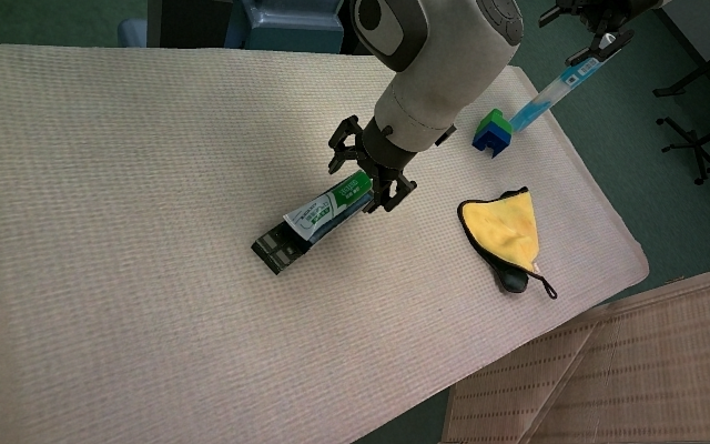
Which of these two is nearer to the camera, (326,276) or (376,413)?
(376,413)

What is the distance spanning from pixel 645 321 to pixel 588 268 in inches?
6.41

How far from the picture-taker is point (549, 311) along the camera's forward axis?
0.88 meters

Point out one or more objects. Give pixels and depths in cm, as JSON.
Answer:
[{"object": "long black bar", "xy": [281, 251], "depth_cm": 64.9}, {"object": "toy block", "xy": [489, 134], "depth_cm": 101.4}]

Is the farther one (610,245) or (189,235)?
(610,245)

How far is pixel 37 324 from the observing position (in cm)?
49.2

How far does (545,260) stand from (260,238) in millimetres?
659

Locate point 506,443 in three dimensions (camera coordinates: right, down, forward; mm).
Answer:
(414, 605, 1126)

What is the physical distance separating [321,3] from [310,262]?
0.70 m

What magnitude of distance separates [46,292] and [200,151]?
0.30 meters

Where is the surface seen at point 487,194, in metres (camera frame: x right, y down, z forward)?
(0.308, -0.063, 0.959)

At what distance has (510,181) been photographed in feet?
3.34

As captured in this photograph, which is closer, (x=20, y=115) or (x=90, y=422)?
(x=90, y=422)

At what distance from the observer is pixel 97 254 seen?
1.818 ft

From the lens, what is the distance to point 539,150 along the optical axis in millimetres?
1141

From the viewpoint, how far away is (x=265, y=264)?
2.131 ft

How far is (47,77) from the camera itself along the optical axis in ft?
2.08

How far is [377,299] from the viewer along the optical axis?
0.71 meters
